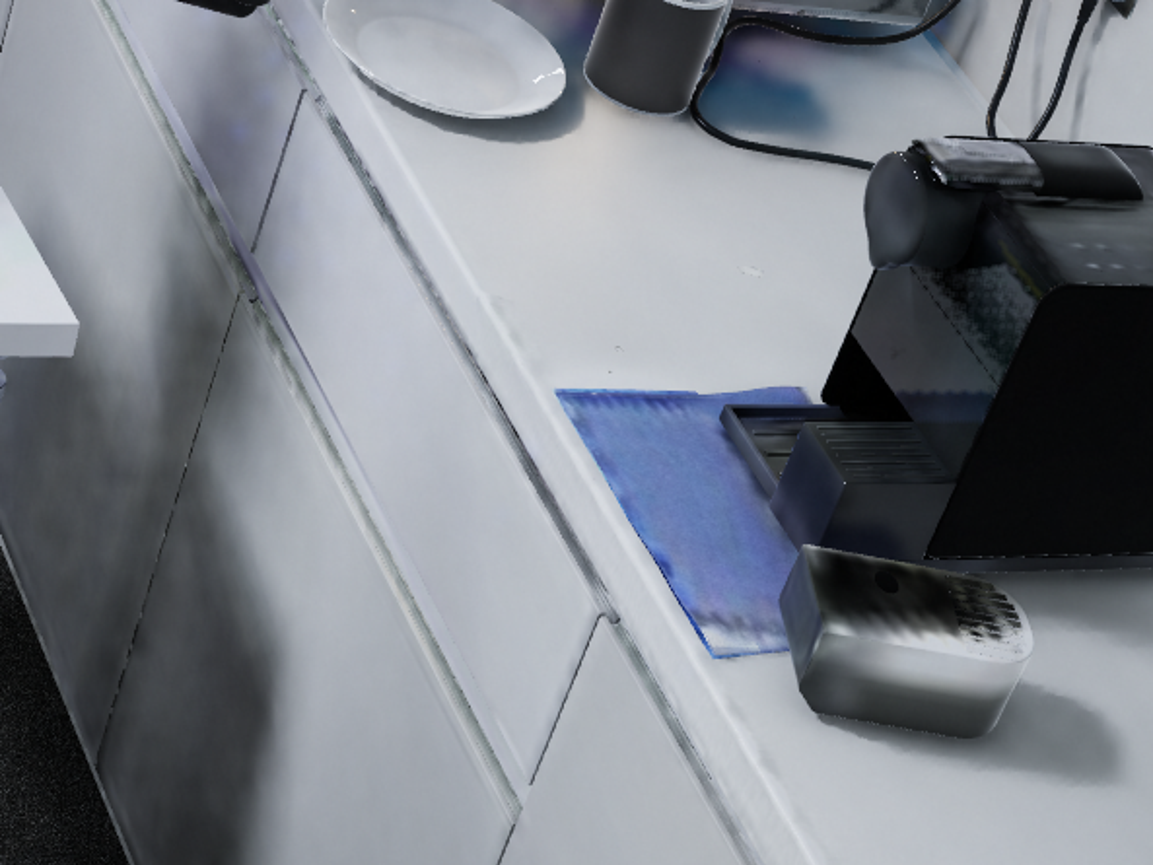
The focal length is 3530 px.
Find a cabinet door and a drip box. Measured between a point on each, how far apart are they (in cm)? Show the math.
Cabinet door: pixel (277, 702), depth ~ 274.7 cm
Drip box: pixel (829, 599), depth ~ 217.0 cm
Offset across the image ~ 42.6 cm
Depth offset = 274.7 - 217.0 = 57.7 cm
Distance = sqrt(offset across the image**2 + depth offset**2) = sqrt(42.6**2 + 57.7**2) = 71.7 cm
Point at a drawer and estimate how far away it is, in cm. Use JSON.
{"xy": [419, 378], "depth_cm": 252.7}
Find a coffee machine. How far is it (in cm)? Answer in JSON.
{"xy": [1132, 387], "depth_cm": 230.3}
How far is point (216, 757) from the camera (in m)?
2.852
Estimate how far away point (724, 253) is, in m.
2.592
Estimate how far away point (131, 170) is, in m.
3.003
